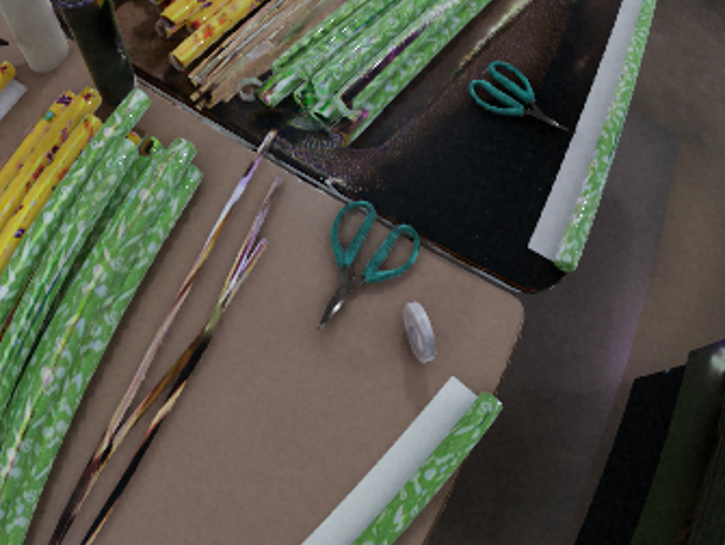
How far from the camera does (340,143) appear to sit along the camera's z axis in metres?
0.598

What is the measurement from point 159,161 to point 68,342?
21.8 centimetres

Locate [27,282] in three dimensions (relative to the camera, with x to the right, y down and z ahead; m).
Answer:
(-0.368, 0.026, 0.479)

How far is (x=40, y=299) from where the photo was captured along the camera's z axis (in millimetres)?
457

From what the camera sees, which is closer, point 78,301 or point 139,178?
point 78,301

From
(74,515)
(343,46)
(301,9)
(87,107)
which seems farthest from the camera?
(301,9)

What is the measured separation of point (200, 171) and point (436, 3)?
403 mm

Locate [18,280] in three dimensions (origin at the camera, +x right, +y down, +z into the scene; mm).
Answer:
(-370, 24, 466)

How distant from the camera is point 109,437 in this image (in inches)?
18.51

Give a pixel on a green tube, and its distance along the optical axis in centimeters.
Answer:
[46,373], 44.2 centimeters

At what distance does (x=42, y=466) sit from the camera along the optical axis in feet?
1.419

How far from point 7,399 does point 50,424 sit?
55 mm

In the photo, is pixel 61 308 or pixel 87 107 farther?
pixel 87 107

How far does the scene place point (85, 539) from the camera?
0.433m

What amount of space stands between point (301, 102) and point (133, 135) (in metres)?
0.214

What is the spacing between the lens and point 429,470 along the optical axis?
1.560 ft

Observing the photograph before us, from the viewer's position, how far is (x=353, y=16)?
615 mm

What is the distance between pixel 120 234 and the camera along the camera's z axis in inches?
19.38
